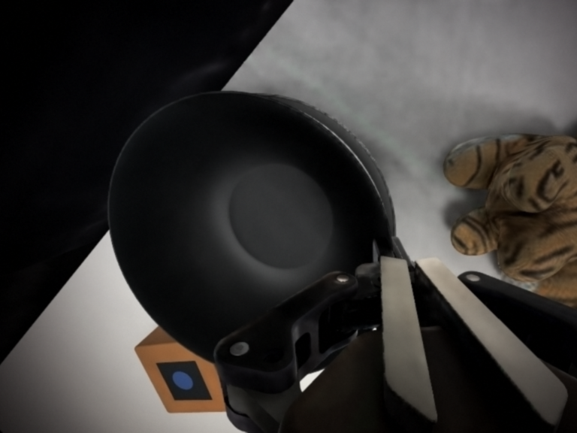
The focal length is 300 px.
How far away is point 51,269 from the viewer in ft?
3.19

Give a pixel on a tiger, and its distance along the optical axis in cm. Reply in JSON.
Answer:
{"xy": [548, 219], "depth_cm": 15.0}

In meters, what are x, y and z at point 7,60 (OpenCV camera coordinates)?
(-0.207, -0.117, 0.252)

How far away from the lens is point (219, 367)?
0.09m

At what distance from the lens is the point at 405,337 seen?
74mm

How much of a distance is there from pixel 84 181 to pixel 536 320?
0.35m

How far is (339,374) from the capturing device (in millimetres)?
78

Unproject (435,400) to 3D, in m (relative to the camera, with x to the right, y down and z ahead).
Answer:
(0.035, 0.044, 0.068)

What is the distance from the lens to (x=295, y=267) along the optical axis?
0.795 feet

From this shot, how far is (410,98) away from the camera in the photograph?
8.26 inches

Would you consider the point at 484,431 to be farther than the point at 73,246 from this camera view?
No

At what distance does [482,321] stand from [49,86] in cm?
31.1

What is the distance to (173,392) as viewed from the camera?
332 millimetres

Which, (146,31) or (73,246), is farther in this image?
(73,246)

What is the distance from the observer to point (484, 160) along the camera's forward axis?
186 millimetres

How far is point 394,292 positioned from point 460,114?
171 millimetres

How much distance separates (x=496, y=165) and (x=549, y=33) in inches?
3.45

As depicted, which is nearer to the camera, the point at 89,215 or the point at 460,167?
the point at 460,167
